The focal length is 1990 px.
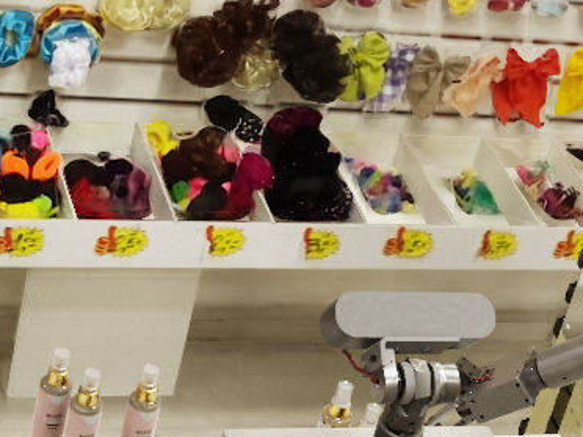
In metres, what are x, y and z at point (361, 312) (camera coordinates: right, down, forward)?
(0.062, 0.083, 1.762)

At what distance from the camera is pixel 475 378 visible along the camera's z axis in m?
2.460

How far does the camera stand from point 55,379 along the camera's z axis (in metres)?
2.517

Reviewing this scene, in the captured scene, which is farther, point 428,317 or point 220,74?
point 220,74

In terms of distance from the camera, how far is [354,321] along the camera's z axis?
1757 mm

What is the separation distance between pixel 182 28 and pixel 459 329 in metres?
2.485

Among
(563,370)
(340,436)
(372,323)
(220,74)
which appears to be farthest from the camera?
(220,74)

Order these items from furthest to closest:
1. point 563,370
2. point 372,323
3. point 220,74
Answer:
point 220,74 → point 563,370 → point 372,323

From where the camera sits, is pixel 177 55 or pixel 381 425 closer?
pixel 381 425

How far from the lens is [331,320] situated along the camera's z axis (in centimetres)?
176.3

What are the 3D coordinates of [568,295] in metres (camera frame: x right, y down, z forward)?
(0.420, 0.117, 3.012)

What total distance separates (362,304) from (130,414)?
83.9 centimetres

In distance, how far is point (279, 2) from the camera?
13.991 ft

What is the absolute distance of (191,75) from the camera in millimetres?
4225

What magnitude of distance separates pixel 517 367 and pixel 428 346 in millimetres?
666

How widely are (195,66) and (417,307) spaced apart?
2.476 metres

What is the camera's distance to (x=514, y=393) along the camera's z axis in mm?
2416

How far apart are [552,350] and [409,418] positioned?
666 mm

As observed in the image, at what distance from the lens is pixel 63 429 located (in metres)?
2.569

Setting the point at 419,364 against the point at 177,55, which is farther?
the point at 177,55

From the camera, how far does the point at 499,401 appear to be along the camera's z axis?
242.9cm

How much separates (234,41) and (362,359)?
248.5 centimetres

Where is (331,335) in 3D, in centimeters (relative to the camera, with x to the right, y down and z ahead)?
(3.6, 10.5, 177.2)
